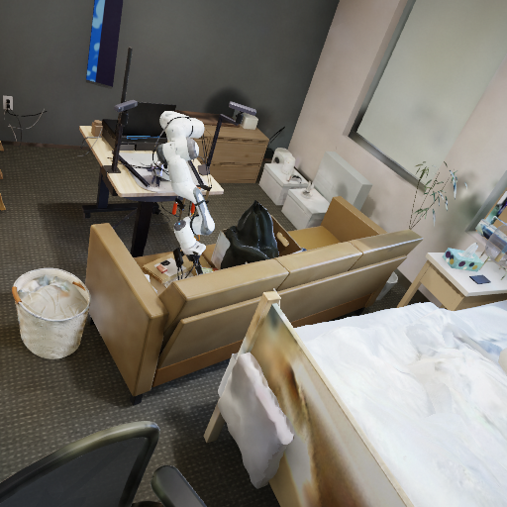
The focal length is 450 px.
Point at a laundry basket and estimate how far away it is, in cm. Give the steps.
Position in the image: (40, 296)
Edge pixels: (46, 268), (64, 357)
Apparent size = √((64 - 46)² + (357 - 268)²) = 91 px
Actual size ≈ 49.4 cm
Distance = focal length · actual size / apparent size = 450 · 49.4 / 91 = 244.3 cm
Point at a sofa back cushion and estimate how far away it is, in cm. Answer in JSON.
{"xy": [333, 261], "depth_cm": 238.4}
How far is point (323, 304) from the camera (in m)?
2.809
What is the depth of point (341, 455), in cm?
141.9
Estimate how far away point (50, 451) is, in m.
2.008
